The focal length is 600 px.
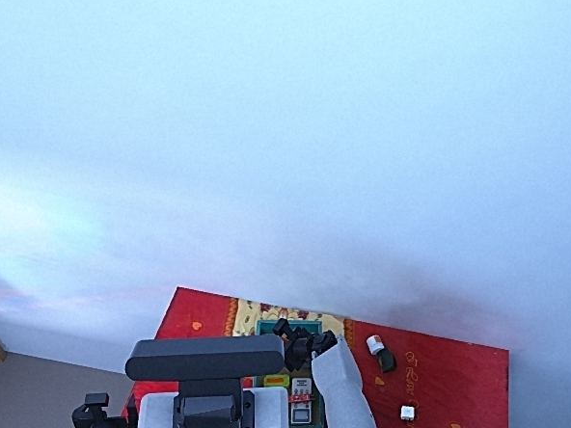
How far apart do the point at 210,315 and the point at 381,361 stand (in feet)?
1.747

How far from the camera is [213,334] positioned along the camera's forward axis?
179.5 cm

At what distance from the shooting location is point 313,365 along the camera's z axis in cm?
147.6

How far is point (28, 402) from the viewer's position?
244.2 cm

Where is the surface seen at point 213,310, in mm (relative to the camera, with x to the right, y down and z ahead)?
(-213, 299, 1848)

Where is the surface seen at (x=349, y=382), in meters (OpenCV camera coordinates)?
(0.151, 0.399, 1.382)

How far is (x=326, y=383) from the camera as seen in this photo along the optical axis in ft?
4.608

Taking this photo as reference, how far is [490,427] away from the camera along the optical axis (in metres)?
1.587

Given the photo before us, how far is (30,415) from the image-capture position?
7.891 feet

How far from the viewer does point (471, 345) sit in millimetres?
1758

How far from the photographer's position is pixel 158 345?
70.8cm

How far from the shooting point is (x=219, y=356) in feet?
2.246

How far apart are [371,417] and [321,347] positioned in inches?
10.22

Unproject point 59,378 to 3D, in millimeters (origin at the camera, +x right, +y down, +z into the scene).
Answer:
(-893, 666, 2507)

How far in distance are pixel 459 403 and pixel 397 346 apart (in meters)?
0.245
